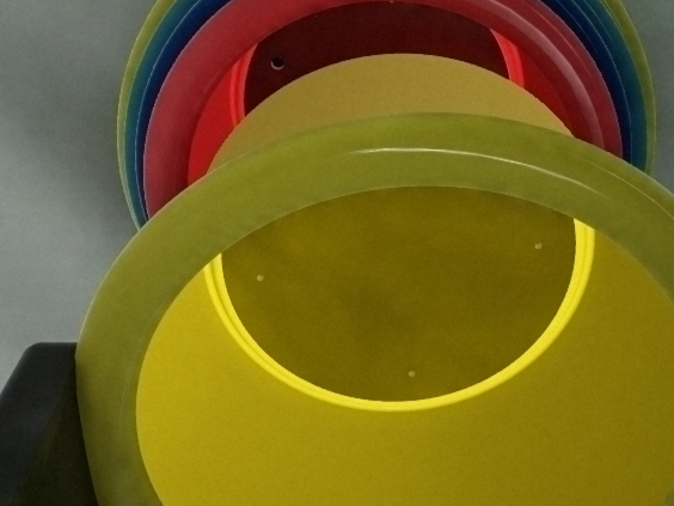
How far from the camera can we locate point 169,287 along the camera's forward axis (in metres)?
0.079

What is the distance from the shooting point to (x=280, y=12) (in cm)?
11.8

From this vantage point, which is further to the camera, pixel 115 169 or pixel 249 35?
pixel 115 169

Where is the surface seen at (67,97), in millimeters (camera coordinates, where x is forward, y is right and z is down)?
(190, -56, -32)

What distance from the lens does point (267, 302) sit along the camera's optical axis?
0.397ft

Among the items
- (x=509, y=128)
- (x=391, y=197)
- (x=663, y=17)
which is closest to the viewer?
(x=509, y=128)

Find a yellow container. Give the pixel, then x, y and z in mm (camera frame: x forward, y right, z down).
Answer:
(441, 439), at (125, 14, 25)

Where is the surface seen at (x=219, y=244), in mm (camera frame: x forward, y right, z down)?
(77, -10, -1)

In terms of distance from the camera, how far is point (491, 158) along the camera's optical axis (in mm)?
72

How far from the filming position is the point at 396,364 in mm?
126

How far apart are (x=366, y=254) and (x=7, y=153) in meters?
0.111

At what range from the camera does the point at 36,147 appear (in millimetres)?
196

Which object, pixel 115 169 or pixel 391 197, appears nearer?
pixel 391 197

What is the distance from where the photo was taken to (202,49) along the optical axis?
0.121 meters

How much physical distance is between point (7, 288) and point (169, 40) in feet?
0.354

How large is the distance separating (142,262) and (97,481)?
2.6 cm

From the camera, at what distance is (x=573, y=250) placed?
117mm
